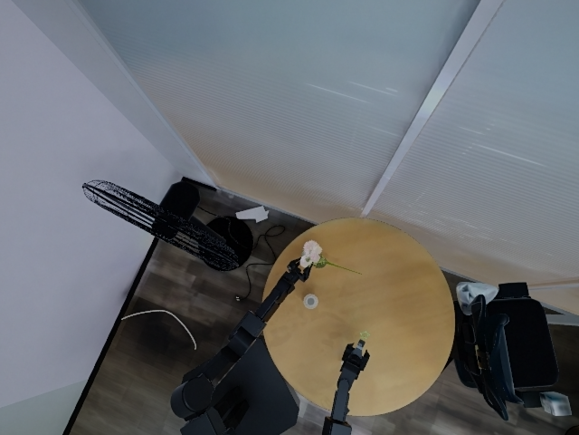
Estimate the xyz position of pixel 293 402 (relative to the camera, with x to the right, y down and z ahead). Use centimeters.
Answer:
(2.5, 115.6, 225.1)

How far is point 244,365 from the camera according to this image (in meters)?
2.318

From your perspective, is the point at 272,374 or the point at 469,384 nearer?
the point at 469,384

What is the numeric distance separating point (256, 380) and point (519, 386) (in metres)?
1.472

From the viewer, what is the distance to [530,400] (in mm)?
1845

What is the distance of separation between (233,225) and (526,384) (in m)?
2.041

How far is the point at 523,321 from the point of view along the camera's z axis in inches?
74.90

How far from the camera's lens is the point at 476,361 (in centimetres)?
178.8

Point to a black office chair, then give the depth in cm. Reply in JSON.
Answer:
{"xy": [488, 364], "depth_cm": 145.6}

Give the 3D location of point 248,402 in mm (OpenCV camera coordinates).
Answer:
(-259, 1163, 2265)

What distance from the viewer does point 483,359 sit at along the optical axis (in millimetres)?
1484

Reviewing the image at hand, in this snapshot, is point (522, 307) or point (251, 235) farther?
point (251, 235)

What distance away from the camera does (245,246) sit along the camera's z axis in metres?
2.723

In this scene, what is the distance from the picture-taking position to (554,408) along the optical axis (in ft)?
5.658

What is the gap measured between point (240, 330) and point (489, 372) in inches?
43.54

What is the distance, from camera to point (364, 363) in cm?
153.7

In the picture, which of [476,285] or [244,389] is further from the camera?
[244,389]

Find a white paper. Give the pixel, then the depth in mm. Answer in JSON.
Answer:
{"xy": [261, 216], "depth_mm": 2782}

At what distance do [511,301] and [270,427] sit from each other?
1593mm
